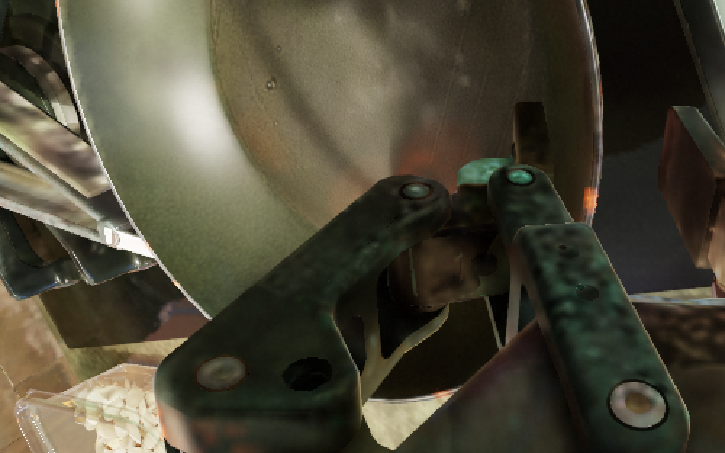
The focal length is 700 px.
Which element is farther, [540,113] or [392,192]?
[540,113]

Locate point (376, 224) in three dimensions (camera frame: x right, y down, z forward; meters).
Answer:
(0.003, -0.001, 0.112)

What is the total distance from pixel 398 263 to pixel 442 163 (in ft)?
0.35

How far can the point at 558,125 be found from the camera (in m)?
0.19

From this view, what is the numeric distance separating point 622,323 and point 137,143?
0.23 meters

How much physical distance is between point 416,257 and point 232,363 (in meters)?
0.04

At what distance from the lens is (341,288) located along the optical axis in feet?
0.33

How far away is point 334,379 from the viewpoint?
8.5 cm

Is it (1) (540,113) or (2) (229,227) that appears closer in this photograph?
(1) (540,113)

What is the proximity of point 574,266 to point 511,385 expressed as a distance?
0.061ft

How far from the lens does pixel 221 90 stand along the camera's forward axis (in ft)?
0.92

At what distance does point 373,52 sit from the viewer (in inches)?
8.87

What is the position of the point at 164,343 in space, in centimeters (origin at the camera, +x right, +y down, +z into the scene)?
(-13.7, 8.1, 54.6)

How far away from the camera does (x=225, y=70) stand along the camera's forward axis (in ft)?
0.90

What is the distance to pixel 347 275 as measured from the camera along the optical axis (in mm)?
102

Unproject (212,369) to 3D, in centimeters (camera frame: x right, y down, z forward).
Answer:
(-1.7, 1.6, 8.8)

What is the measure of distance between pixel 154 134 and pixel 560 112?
0.536ft

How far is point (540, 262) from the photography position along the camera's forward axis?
9.4 centimetres

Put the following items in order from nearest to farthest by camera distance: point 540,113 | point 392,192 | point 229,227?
1. point 392,192
2. point 540,113
3. point 229,227

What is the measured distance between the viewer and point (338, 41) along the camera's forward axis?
0.23 meters

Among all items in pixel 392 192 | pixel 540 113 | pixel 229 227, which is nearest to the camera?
pixel 392 192

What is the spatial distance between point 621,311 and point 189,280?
215 mm
